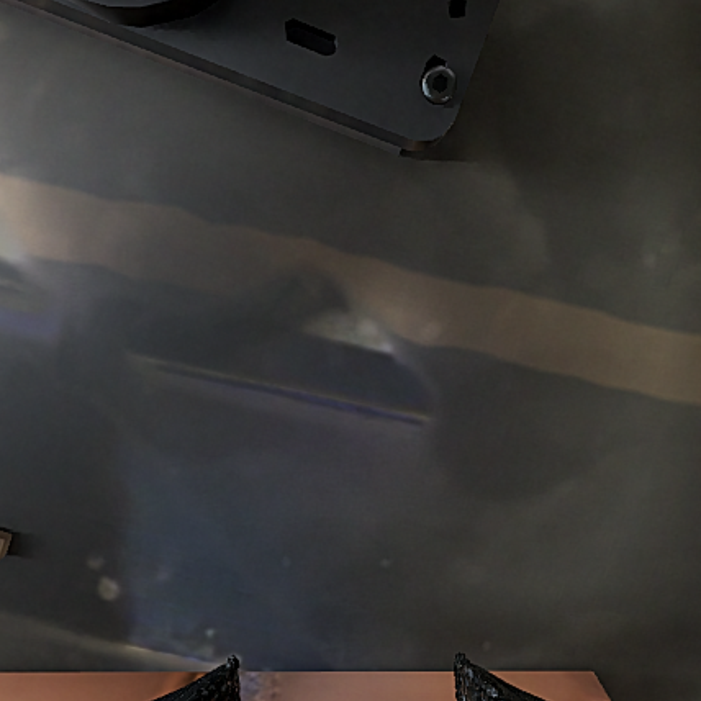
Give the 3D distance separating pixel (113, 549) and pixel (82, 110). -> approx 16.5 cm
What's the distance from my viewpoint to pixel (22, 246)? -> It's about 14.6 cm away.
Distance of pixel (110, 616) from the lens? -> That's 17.4 cm.
